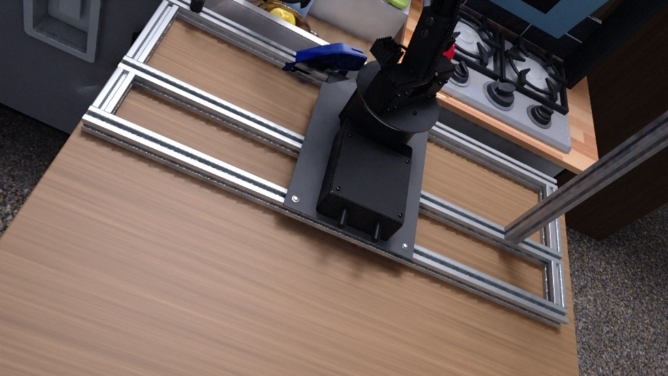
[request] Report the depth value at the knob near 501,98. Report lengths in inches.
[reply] Around 34 inches
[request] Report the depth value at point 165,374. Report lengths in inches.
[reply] Around 18 inches
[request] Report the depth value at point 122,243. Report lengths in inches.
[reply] Around 20 inches
